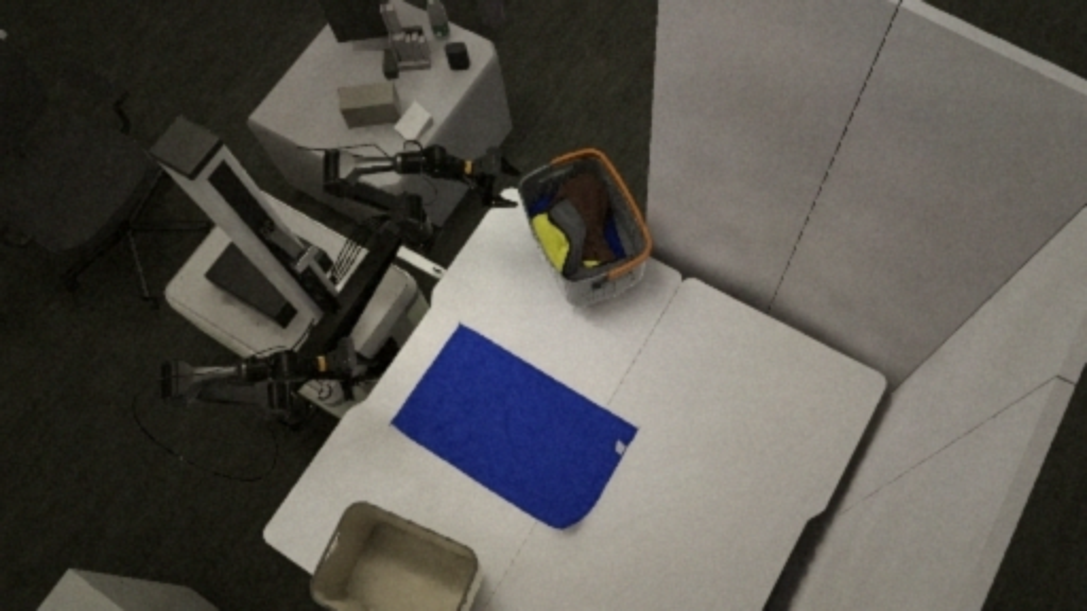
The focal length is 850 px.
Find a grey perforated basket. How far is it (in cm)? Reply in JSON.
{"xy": [589, 291], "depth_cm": 228.2}
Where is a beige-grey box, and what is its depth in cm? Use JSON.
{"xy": [378, 96], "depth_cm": 283.7}
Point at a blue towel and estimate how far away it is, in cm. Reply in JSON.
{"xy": [559, 455], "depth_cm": 222.9}
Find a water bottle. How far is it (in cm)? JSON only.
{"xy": [438, 13], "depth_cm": 292.2}
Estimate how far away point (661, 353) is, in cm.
231.3
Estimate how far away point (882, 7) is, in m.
1.299
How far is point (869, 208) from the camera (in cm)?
173.0
